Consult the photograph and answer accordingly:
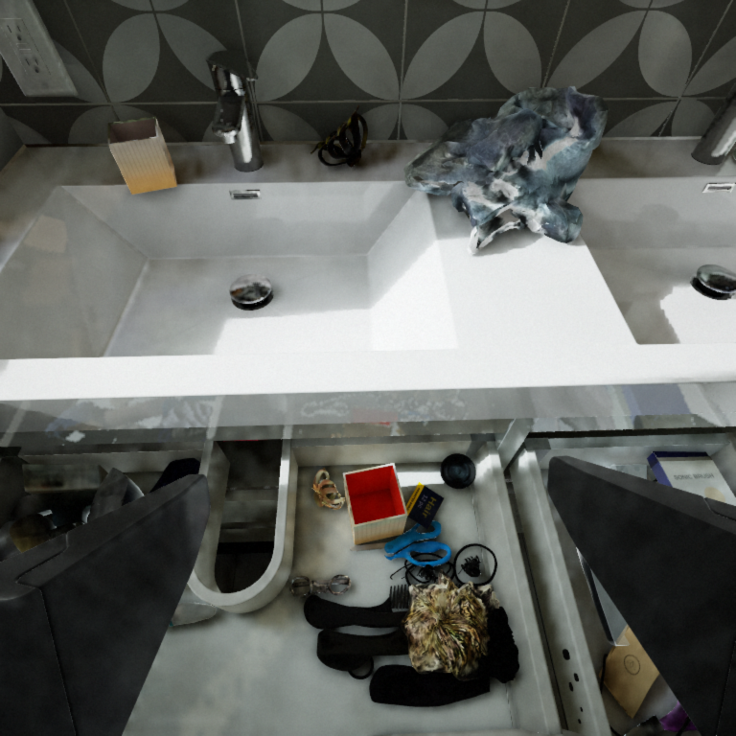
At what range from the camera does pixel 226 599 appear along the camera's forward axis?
1.634 feet

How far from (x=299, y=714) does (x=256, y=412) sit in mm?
351

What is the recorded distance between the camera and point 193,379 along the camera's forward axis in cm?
44.6

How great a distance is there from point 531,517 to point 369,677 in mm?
283

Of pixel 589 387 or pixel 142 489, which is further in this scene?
pixel 142 489

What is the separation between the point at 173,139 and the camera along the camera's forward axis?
71.8 centimetres

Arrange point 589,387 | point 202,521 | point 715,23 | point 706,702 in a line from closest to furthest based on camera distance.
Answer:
1. point 706,702
2. point 202,521
3. point 589,387
4. point 715,23

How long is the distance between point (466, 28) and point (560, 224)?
31.8cm

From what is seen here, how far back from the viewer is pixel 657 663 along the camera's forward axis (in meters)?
0.078

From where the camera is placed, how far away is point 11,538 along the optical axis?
554 millimetres

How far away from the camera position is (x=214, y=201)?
677 millimetres

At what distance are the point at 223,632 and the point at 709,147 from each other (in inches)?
39.15

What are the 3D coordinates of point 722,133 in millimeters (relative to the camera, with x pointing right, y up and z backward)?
(540, 357, -661)

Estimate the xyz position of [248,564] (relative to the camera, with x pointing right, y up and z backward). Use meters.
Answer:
(-0.322, -0.531, -1.171)

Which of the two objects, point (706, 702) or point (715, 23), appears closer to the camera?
point (706, 702)

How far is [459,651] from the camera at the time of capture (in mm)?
492

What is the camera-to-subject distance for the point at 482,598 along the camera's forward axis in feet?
1.755
